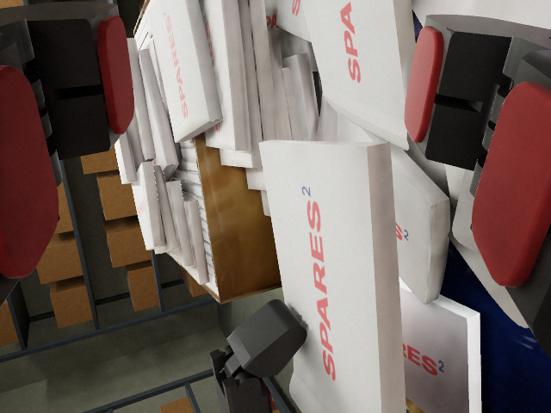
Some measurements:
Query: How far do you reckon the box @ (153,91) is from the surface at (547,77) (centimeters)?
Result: 69.0
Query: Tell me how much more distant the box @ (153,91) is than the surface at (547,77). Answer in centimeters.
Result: 62.5
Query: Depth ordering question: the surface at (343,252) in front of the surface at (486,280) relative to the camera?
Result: yes
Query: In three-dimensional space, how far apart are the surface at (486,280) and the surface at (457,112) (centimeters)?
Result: 25.4
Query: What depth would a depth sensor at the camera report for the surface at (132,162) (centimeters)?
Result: 72.9
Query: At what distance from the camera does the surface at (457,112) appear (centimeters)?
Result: 12.6
